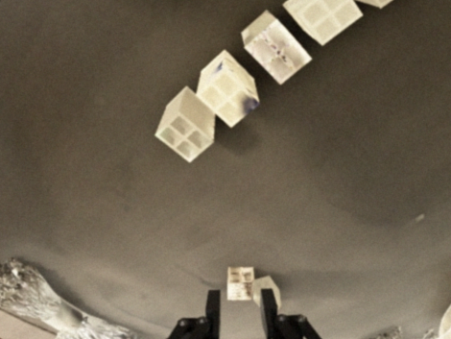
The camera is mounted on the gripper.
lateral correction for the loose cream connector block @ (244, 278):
3 millimeters to the right
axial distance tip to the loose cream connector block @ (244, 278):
25 millimeters
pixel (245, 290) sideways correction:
4 millimeters to the right
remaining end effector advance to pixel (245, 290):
23 millimeters
